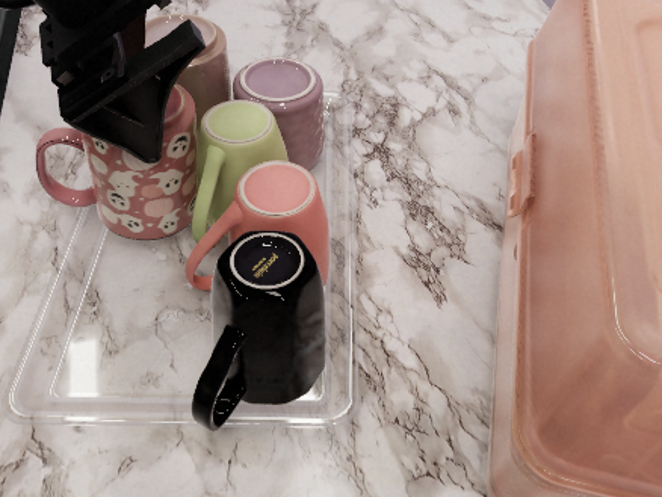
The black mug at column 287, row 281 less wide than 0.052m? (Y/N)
N

